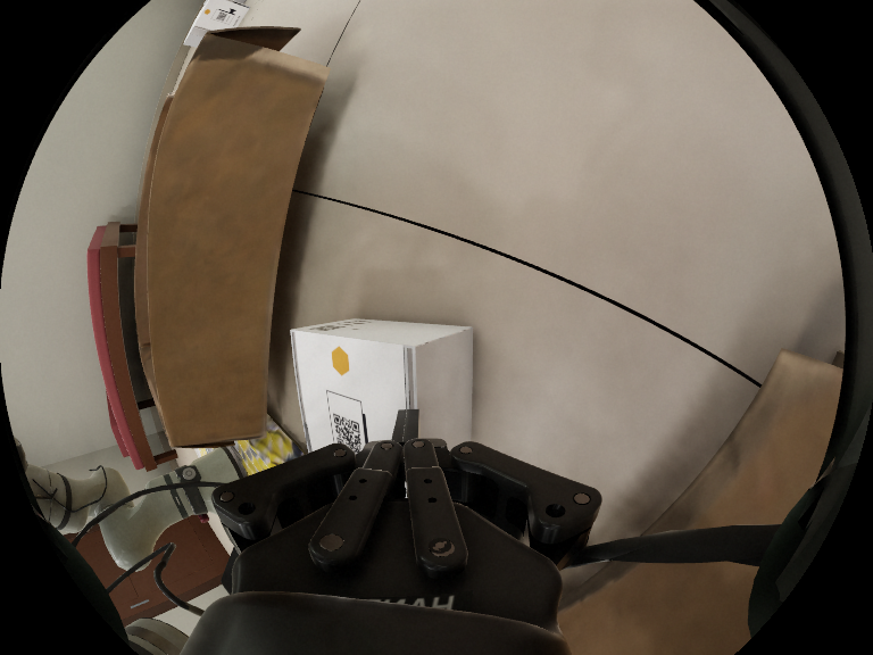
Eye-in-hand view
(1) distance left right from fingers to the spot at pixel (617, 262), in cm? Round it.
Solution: About 13 cm right, I think.
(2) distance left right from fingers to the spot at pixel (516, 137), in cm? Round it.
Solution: About 7 cm right, I think.
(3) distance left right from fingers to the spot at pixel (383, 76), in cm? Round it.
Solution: About 4 cm left, I think.
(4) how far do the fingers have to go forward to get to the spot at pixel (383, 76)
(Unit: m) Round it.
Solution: 0.12 m or so.
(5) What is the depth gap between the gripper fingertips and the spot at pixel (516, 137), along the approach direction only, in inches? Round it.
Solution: Something like 2 in.
